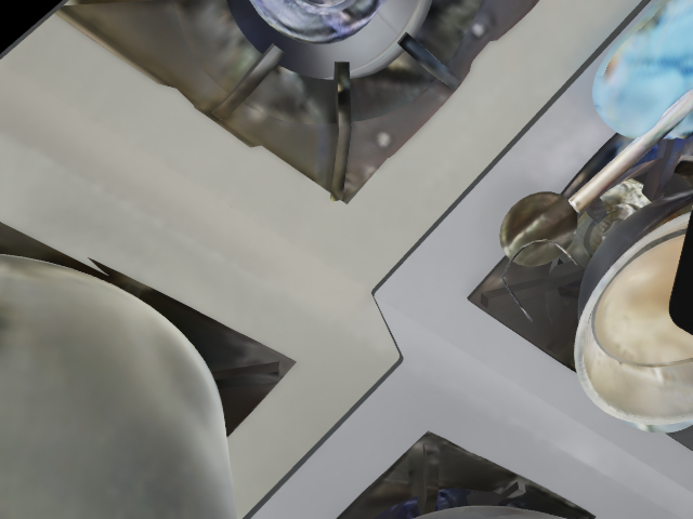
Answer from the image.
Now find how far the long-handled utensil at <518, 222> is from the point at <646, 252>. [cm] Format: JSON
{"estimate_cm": 11.9}
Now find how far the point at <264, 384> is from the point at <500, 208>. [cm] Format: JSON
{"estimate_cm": 28.9}
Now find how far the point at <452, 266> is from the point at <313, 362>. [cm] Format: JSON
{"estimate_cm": 19.6}
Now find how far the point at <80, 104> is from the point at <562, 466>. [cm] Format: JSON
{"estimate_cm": 60.5}
